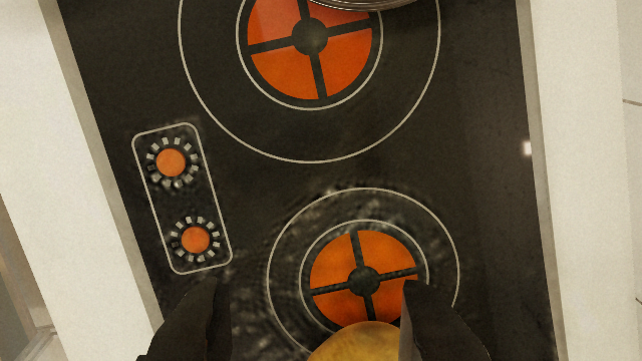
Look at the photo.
estimated depth of pixel (564,44) - 236 mm.
pixel (132,347) distance from pixel (381,248) - 131 mm.
pixel (132,347) range from camera - 270 mm.
pixel (466,76) observed depth - 235 mm.
